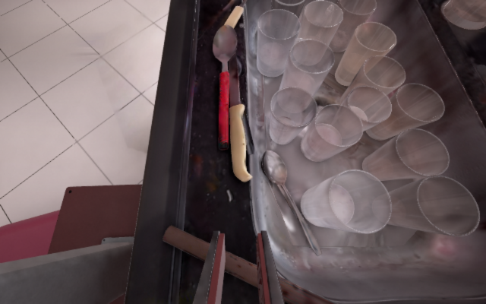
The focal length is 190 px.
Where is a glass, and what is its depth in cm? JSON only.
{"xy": [322, 207], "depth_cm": 22.8}
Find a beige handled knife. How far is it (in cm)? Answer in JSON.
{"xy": [238, 128], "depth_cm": 22.5}
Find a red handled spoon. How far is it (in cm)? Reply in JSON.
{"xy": [229, 39], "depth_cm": 27.9}
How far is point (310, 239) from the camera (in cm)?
30.1
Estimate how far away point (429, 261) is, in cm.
28.2
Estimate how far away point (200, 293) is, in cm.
7.7
